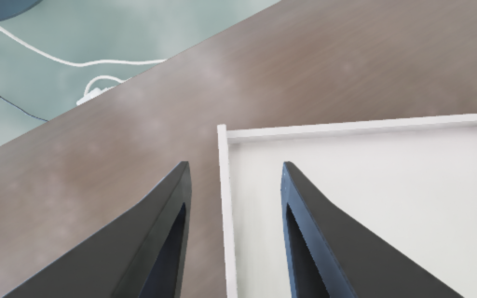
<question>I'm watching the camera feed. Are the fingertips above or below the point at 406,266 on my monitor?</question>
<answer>above</answer>
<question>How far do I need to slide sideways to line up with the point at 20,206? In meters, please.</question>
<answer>left: 0.155 meters</answer>
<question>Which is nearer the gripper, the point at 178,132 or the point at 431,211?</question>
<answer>the point at 431,211</answer>
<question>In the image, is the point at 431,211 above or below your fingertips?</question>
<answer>below</answer>
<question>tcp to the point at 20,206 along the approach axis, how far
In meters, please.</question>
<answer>0.070 meters</answer>
